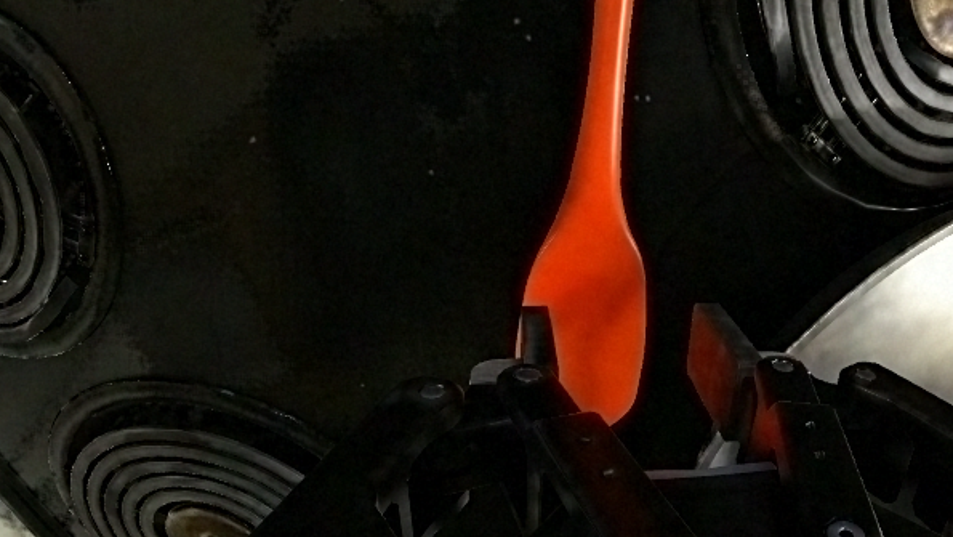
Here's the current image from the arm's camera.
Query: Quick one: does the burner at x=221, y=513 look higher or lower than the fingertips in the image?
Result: lower
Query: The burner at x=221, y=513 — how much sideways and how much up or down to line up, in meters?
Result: left by 0.188 m and down by 0.155 m
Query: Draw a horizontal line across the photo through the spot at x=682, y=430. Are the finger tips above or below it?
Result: above
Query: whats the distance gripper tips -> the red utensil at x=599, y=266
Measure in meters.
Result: about 0.075 m
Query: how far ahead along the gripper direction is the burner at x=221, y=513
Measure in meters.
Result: about 0.091 m
